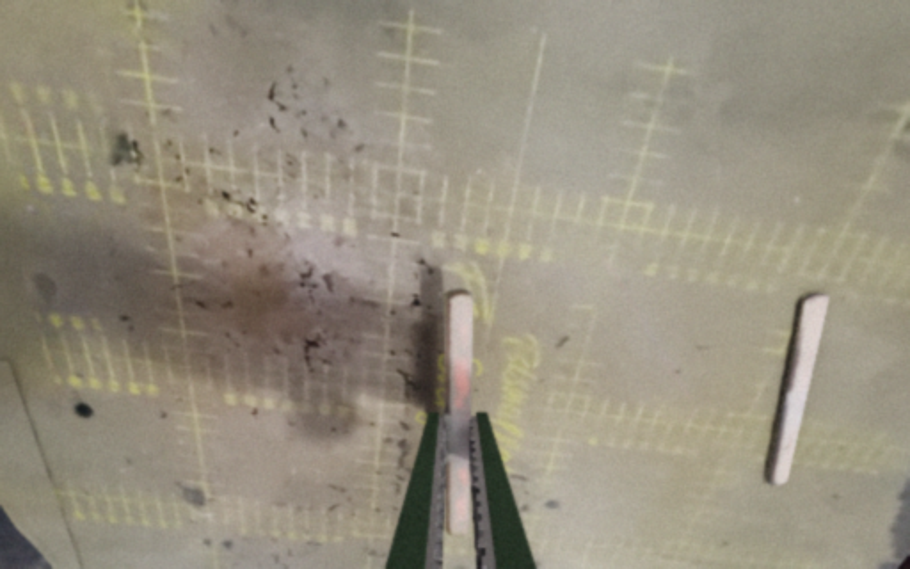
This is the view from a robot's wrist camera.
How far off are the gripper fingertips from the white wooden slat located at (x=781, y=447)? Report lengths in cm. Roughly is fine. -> Roughly 19 cm.
